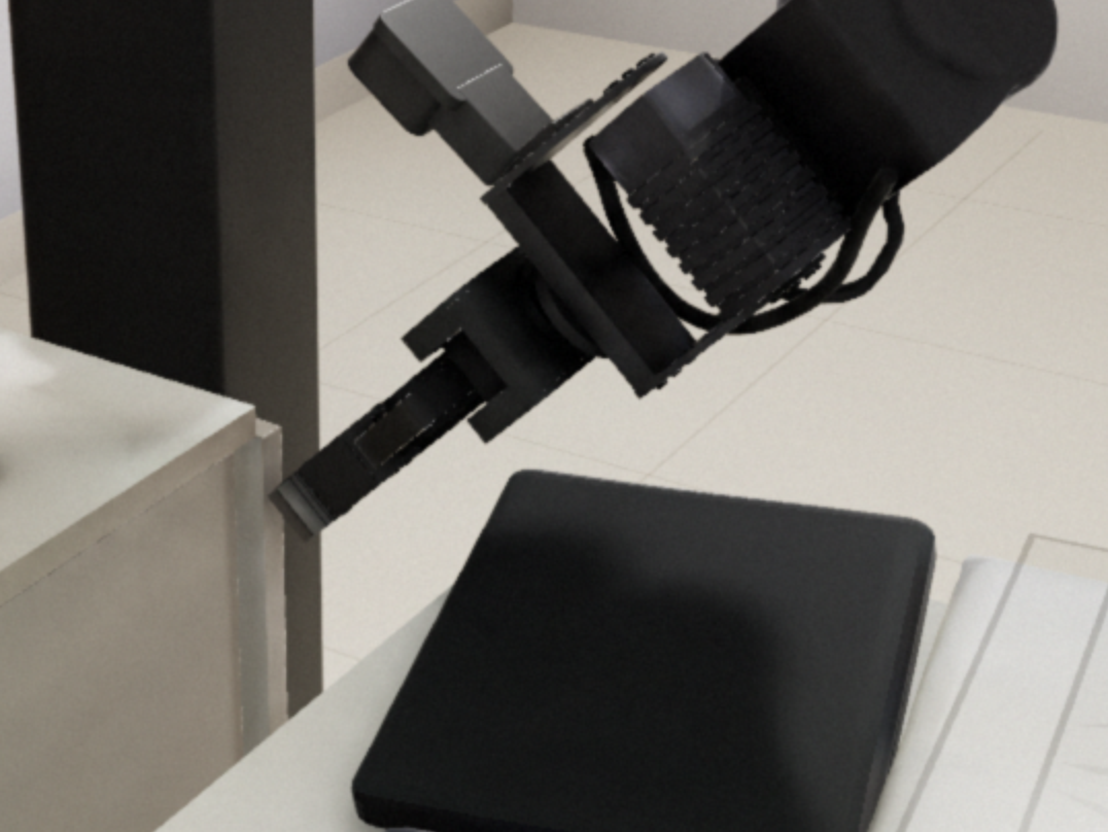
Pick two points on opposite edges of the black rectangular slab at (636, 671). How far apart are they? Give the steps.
Physical span ≈ 17.7 cm
Edges: (428, 632), (903, 721)
Span in the image = √((903 − 428)² + (721 − 632)²) = 483 px
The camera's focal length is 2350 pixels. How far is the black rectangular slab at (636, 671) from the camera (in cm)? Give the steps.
Distance from the camera = focal length × physical span ÷ span in the image = 2350 × 17.7 ÷ 483 = 86.1 cm
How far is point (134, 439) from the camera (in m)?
0.970
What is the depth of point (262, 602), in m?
1.043
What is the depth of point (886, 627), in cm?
89.0
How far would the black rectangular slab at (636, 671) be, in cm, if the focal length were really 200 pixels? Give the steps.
Distance from the camera = focal length × physical span ÷ span in the image = 200 × 17.7 ÷ 483 = 7.3 cm
